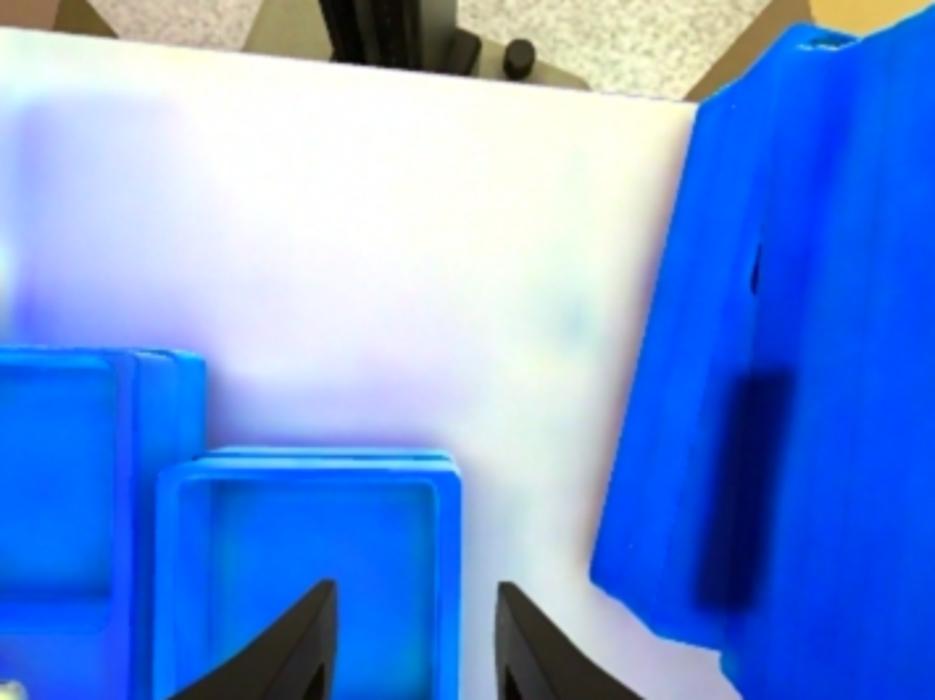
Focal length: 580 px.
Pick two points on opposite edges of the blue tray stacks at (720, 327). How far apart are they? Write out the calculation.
Actual size: about 15.8 cm
Edge pixels: (650, 630), (790, 26)
Size in the image = sqrt((790 - 650)^2 + (630 - 26)^2) = 620 px
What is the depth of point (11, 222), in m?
0.19
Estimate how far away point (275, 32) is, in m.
0.75
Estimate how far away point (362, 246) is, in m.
0.20
